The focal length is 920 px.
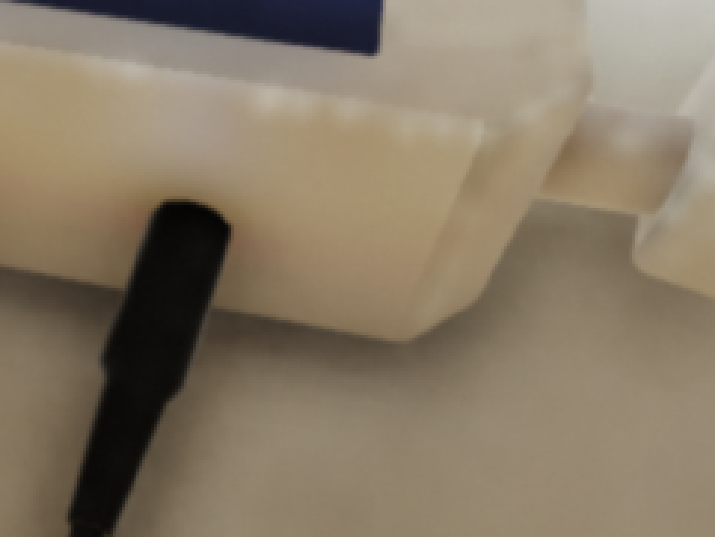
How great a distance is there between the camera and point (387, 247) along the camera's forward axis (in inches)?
3.78

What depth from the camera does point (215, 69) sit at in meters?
0.081

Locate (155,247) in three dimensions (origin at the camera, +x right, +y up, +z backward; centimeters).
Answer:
(-2.0, 0.2, -8.9)

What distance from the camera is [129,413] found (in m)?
0.081

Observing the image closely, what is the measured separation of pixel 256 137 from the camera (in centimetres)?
8.4

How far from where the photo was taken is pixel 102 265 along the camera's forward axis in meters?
0.103

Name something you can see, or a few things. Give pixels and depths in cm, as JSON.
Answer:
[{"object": "black power plug", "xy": [182, 283], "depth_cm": 8.8}]

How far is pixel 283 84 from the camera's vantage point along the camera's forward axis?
8.1 cm

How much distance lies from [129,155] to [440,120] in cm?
2.9

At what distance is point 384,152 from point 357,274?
1.9cm

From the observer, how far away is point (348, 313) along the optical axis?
106 millimetres

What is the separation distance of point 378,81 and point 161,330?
1.19 inches

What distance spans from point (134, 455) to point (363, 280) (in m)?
0.032

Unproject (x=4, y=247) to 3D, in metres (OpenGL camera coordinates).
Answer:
(-0.041, 0.002, -0.102)

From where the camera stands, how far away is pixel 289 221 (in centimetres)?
9.4
